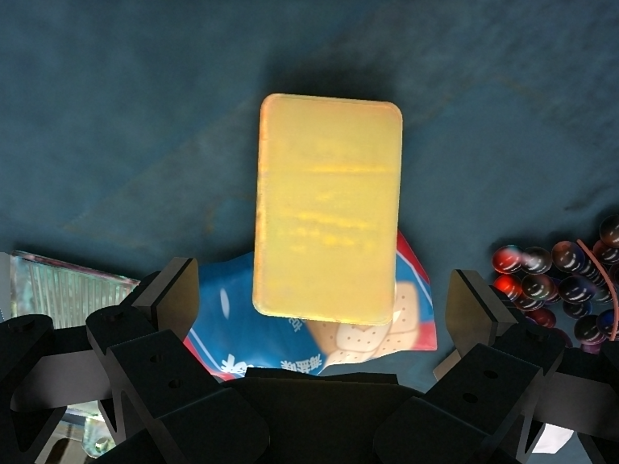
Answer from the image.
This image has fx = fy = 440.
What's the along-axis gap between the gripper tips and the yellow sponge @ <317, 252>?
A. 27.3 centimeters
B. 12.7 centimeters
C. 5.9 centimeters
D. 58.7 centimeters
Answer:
C. 5.9 centimeters
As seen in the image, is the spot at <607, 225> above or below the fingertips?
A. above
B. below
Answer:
A. above
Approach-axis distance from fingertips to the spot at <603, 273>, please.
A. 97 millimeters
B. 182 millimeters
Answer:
A. 97 millimeters
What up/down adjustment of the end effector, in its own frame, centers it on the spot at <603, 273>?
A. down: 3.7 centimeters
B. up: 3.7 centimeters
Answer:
A. down: 3.7 centimeters
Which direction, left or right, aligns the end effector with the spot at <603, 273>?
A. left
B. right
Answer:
B. right
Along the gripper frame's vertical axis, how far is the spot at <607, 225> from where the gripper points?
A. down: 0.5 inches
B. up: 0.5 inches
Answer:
A. down: 0.5 inches
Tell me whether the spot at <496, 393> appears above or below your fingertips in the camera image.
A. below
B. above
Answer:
A. below
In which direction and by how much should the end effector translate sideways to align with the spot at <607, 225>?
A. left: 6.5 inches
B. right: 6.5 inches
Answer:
B. right: 6.5 inches
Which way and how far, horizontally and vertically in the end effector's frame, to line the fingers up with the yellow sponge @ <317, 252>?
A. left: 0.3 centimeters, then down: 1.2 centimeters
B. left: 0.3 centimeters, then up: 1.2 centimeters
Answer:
A. left: 0.3 centimeters, then down: 1.2 centimeters
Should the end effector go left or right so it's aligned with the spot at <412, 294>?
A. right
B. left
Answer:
A. right
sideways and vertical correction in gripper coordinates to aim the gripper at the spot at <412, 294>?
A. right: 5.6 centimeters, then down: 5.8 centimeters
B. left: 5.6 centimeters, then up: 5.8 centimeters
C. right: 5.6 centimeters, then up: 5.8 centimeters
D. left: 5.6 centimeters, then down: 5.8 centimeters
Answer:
A. right: 5.6 centimeters, then down: 5.8 centimeters
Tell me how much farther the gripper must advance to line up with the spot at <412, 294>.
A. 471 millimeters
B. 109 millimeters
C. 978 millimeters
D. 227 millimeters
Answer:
B. 109 millimeters
